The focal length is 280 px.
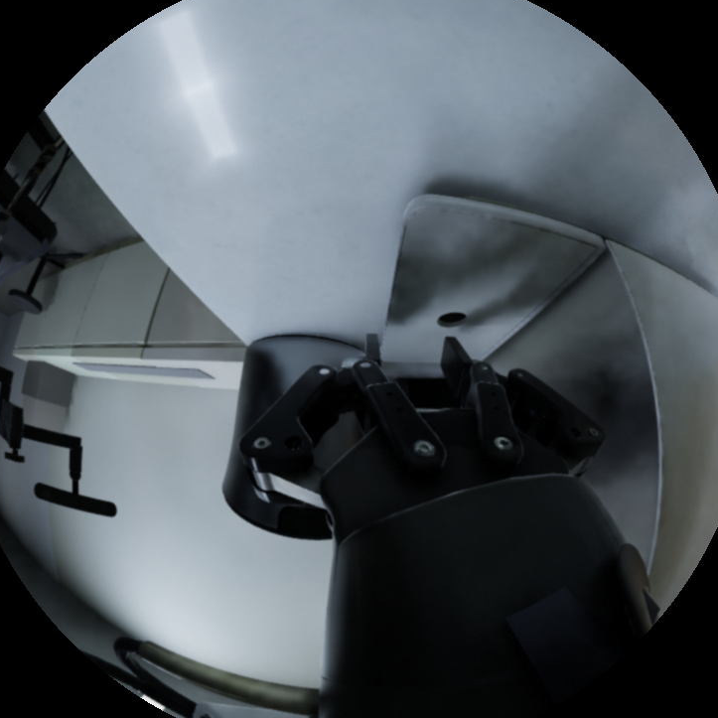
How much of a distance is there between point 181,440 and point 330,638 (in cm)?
146.5

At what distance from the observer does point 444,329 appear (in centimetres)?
17.8

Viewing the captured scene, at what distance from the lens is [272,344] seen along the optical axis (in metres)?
0.25

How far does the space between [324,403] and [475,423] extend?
0.06 metres

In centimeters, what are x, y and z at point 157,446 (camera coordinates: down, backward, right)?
(46.0, -112.7, -106.0)

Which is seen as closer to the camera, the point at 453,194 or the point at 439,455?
the point at 439,455

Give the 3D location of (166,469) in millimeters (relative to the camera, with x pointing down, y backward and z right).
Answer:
(566, -1092, -987)

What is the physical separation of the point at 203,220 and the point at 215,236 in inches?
0.53

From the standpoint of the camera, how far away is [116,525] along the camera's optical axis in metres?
0.96

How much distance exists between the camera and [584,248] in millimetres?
87

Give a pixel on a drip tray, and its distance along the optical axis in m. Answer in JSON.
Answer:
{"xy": [570, 229], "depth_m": 0.084}

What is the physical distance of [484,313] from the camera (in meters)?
0.15

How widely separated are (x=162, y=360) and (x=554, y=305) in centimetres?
105.4

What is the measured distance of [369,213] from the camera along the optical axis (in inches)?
4.53

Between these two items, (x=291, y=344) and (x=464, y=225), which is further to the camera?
(x=291, y=344)

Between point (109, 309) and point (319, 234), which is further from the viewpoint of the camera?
point (109, 309)

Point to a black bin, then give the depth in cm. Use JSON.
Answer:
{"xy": [296, 527], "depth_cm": 18.8}

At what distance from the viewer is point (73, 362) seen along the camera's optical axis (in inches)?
35.66

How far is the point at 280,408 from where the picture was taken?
9.2 centimetres
